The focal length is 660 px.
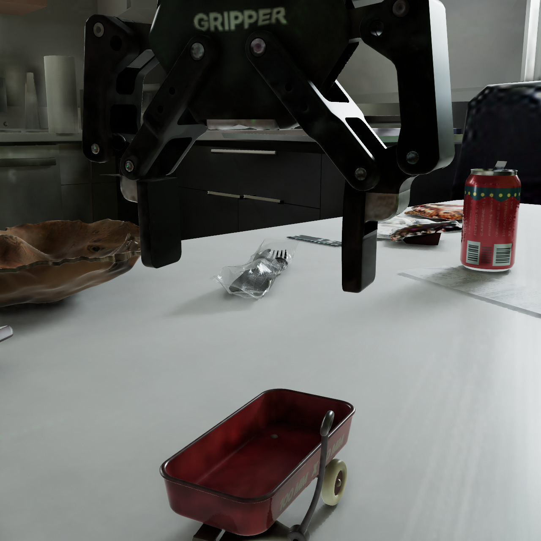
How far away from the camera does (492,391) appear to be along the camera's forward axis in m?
0.444

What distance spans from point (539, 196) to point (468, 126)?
34.1cm

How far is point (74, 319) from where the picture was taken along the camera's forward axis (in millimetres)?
604

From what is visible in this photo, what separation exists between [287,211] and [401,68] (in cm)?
194.6

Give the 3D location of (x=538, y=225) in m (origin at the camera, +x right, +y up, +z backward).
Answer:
(0.488, 0.083, -1.194)

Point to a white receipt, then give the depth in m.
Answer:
(453,277), 0.768 m

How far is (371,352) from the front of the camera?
51.9 cm

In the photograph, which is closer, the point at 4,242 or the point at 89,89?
the point at 89,89

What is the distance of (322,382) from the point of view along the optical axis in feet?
1.502

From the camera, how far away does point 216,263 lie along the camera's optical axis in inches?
33.43

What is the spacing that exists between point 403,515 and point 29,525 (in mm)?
169

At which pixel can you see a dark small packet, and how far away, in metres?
[424,230], 0.977 metres

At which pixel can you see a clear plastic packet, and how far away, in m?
(272,251), 0.838 m

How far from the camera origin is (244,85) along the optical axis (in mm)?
243

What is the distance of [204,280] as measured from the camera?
757 mm

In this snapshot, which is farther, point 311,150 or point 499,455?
point 311,150

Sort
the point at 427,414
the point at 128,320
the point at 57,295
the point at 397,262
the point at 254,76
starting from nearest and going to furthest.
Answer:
the point at 254,76 → the point at 427,414 → the point at 128,320 → the point at 57,295 → the point at 397,262

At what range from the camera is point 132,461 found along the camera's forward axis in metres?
0.350

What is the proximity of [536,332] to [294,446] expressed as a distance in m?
0.342

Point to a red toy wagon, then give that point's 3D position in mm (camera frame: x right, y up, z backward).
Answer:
[244, 478], at (-11, -90, -284)

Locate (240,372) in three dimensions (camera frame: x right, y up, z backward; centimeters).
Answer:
(-2.2, -7.4, -47.5)

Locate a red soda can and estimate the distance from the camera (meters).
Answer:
(489, 203), 0.783 meters

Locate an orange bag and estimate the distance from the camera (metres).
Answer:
(430, 212), 1.263 metres
